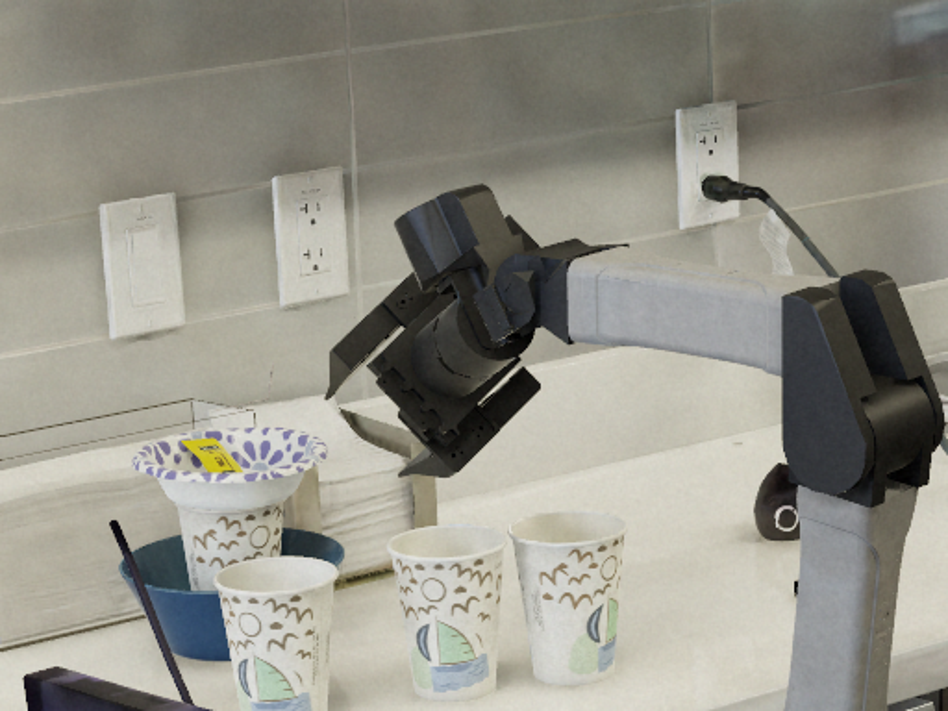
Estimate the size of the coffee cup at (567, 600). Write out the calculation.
Physical size ≈ 13.3 cm
Opposite edges: (567, 511), (567, 684)
Apparent size = 684 − 511 = 173 px
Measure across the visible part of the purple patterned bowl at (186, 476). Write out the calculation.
Physical size ≈ 13.1 cm
Opposite edges: (135, 469), (306, 469)
Apparent size = 306 − 135 = 171 px
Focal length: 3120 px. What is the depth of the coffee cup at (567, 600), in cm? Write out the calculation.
Distance = focal length × physical size ÷ apparent size = 3120 × 13.3 ÷ 173 = 239.9 cm
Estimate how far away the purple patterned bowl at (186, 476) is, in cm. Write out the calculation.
Distance = focal length × physical size ÷ apparent size = 3120 × 13.1 ÷ 171 = 239.0 cm
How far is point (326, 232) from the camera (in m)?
2.707
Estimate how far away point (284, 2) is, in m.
2.654
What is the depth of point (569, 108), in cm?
284.3
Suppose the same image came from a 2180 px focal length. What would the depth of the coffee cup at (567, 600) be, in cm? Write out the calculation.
Distance = focal length × physical size ÷ apparent size = 2180 × 13.3 ÷ 173 = 167.6 cm
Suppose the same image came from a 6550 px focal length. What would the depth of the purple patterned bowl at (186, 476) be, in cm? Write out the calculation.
Distance = focal length × physical size ÷ apparent size = 6550 × 13.1 ÷ 171 = 501.8 cm
